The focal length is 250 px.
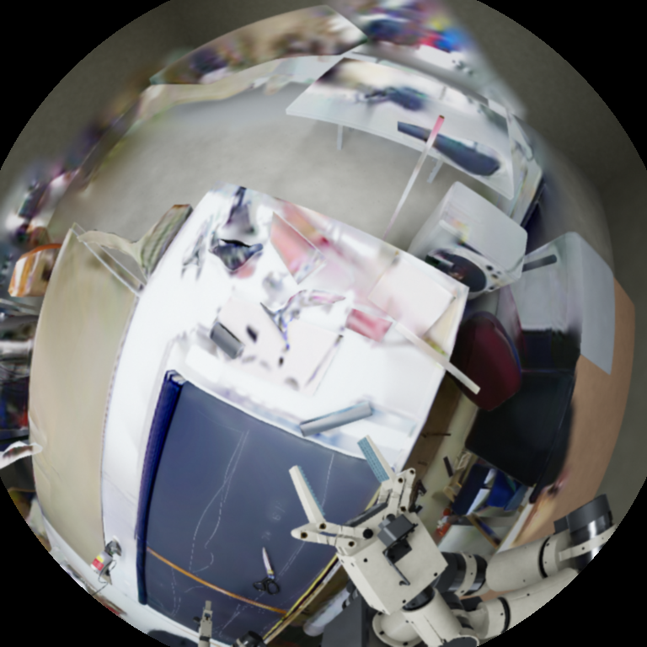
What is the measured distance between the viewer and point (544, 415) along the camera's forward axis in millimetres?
805

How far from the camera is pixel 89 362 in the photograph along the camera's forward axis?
68.4cm

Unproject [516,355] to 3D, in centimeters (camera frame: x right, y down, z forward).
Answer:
(103.3, 16.9, 102.9)

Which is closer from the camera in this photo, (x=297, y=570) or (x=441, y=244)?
(x=297, y=570)

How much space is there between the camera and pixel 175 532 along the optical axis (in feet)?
1.935

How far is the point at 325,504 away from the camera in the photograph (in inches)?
24.34

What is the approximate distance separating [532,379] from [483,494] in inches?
29.42

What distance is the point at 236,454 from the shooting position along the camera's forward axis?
0.641 metres

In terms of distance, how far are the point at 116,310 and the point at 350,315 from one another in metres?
0.866

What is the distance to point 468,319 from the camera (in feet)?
3.972

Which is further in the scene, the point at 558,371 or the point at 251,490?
the point at 558,371

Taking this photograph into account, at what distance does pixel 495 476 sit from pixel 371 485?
1041 mm

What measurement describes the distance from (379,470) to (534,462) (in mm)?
1171

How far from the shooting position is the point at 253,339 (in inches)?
27.35

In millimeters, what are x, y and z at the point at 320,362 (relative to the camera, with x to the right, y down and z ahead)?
(-8, 110, 685)

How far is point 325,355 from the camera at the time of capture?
0.688 meters

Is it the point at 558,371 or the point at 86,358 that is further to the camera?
the point at 558,371

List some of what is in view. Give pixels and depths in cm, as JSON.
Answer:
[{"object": "flat salmon-pink quadrilateral", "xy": [304, 262], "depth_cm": 70.9}, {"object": "dark small bag", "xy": [229, 248], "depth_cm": 68.2}, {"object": "pale rectangular sheet", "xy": [424, 296], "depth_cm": 70.7}, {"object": "beige fabric sheet", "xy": [88, 288], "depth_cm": 72.5}, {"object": "dark grey rectangular block", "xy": [231, 347], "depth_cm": 66.8}]
